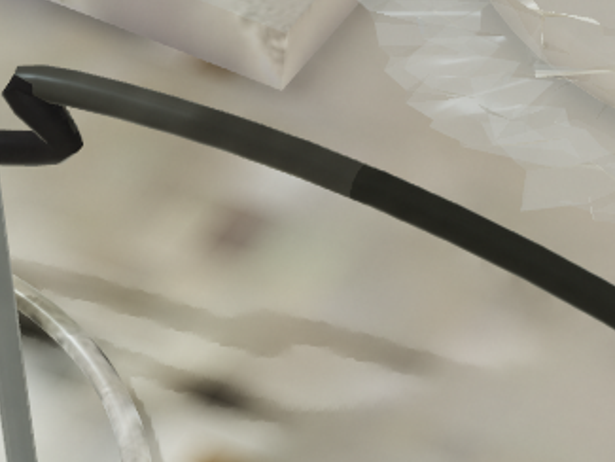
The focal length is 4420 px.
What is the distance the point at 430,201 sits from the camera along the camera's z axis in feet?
2.36

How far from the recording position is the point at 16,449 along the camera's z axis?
665 millimetres

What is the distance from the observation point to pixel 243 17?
81.7 centimetres

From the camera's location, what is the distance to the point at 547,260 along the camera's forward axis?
0.71 m

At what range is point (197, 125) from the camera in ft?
2.39

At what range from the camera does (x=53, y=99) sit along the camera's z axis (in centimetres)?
73.6

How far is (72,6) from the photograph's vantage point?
835 mm

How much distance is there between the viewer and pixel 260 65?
2.687ft
